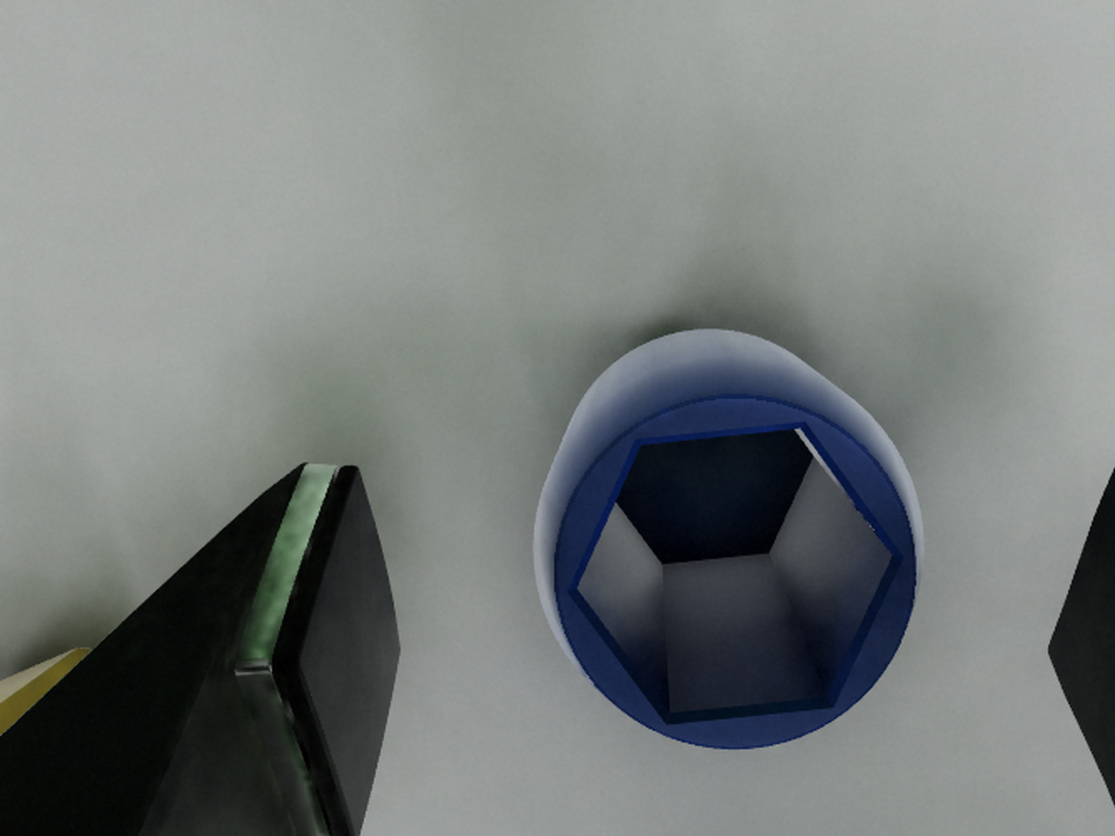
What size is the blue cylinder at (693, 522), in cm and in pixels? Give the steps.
Real size ~ 4.0 cm
Opposite edges: (567, 427), (887, 667)
Size in pixels = sqrt((887 - 567)**2 + (667 - 427)**2) = 400 px
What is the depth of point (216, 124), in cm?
14.4
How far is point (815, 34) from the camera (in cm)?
14.3
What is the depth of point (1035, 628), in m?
0.149
